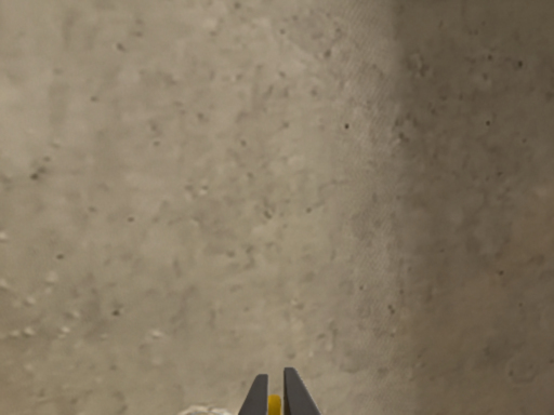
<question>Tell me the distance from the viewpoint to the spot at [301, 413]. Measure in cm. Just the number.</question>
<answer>7.7</answer>
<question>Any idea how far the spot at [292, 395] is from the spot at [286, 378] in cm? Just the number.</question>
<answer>0.9</answer>
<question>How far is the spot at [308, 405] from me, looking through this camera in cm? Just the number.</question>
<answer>8.0</answer>
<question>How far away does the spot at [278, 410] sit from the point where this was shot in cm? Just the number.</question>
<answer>8.9</answer>
